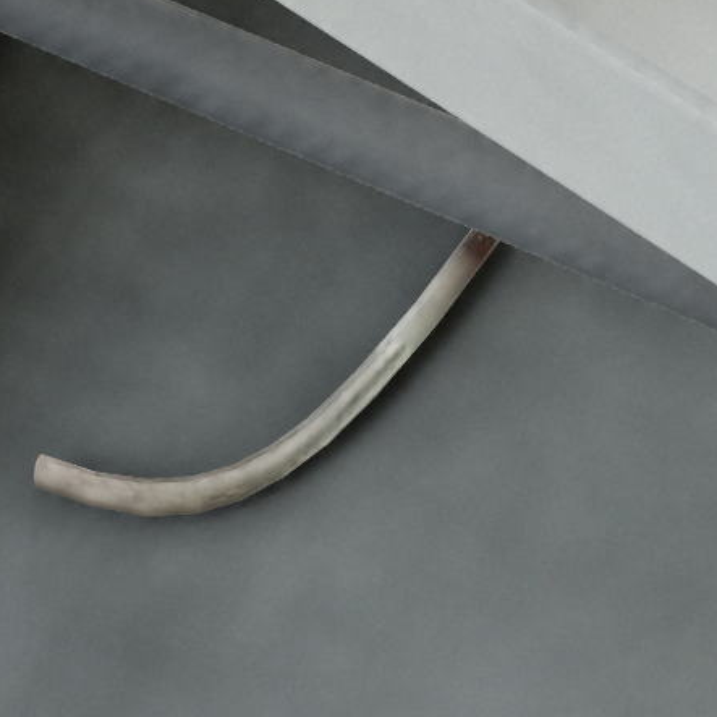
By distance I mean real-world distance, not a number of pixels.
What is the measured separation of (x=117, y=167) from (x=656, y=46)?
23.4 centimetres

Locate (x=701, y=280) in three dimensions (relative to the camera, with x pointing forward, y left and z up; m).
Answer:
(0.298, -0.040, 0.009)

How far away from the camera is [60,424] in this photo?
351 mm

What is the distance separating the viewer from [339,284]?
1.197ft

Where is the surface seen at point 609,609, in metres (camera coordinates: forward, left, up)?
(0.334, -0.032, -0.032)

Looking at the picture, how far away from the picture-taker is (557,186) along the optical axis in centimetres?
30.1

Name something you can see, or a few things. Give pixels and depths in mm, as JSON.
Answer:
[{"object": "thin hook rod", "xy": [240, 483], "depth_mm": 340}]

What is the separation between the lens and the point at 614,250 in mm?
300

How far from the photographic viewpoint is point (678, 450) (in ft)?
1.142

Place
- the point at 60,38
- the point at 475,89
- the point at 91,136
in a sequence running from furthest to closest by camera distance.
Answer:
the point at 91,136 > the point at 60,38 > the point at 475,89

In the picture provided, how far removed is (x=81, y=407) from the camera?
0.353 m

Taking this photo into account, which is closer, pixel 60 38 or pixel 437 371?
pixel 60 38

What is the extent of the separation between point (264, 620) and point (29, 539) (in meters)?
0.033

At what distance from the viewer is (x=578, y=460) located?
13.67 inches

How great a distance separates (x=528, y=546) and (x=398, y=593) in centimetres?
1.9

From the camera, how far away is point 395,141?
304mm

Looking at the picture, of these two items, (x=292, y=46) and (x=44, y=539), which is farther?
(x=292, y=46)
